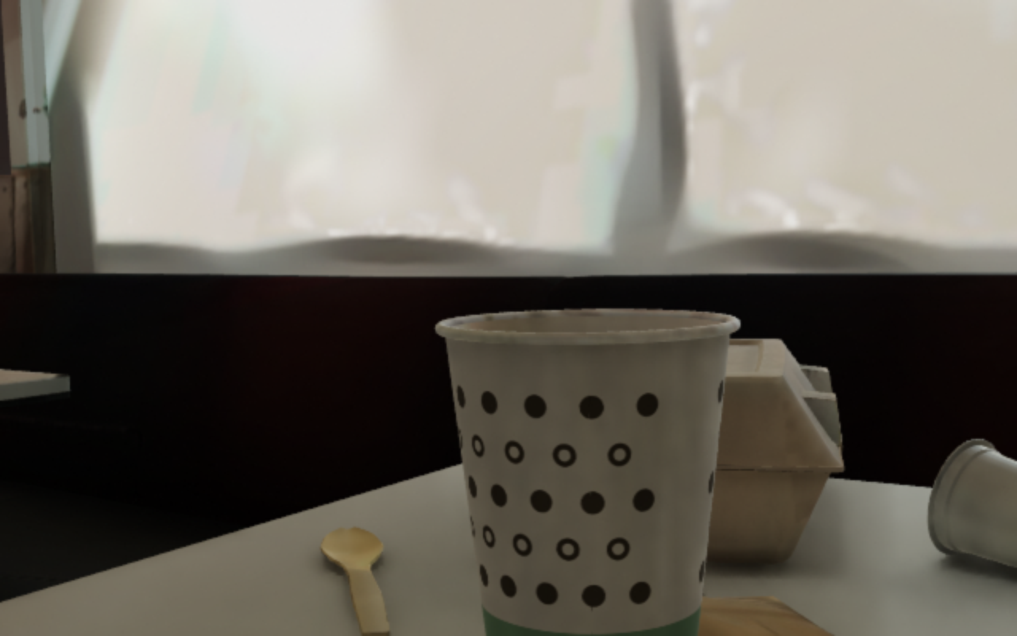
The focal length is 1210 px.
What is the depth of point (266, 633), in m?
0.428
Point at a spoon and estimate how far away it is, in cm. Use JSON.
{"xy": [367, 609], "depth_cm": 44.2}
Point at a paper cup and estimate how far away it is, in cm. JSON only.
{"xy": [603, 555], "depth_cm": 32.4}
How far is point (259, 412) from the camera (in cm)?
167.1
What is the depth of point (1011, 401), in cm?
110.6
